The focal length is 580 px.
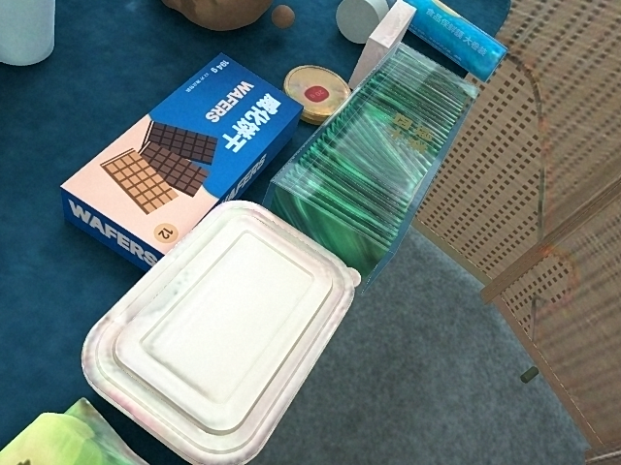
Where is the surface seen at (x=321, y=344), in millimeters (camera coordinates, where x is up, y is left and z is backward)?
(-80, -8, -412)

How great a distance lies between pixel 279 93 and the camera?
547 millimetres

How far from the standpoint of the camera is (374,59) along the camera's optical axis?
0.606 m

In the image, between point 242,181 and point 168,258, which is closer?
point 168,258

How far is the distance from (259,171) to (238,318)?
0.181m

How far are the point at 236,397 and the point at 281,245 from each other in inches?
4.81

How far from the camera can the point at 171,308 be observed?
389mm

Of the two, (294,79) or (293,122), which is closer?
(293,122)

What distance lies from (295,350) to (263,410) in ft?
0.158

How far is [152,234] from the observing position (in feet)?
1.411

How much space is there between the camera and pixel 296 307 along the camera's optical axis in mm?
415

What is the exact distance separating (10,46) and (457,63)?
497mm

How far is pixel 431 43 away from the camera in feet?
2.350

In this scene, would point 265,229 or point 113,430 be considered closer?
point 113,430

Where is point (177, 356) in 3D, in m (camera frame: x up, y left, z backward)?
(-0.081, 0.087, -0.374)

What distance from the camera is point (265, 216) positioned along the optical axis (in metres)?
0.455

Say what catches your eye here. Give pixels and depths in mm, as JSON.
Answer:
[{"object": "green box", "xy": [358, 210], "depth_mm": 459}]

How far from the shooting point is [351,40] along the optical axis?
0.686m
